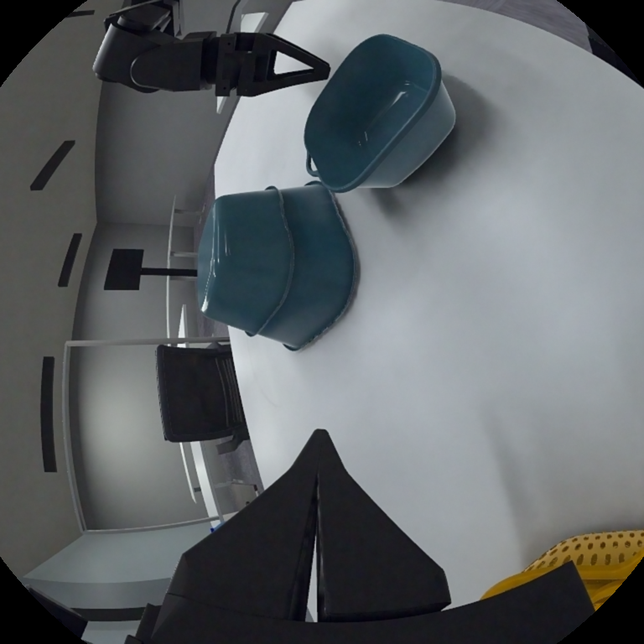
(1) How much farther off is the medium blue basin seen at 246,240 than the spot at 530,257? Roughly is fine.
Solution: 5 inches
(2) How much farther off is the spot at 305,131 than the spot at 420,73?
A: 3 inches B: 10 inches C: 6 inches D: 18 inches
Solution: A
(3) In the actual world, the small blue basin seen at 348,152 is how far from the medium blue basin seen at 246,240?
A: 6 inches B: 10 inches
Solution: A
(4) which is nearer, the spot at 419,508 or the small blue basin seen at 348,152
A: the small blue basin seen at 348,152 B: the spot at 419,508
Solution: B
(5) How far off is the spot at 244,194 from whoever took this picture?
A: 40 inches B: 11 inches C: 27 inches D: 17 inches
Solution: B
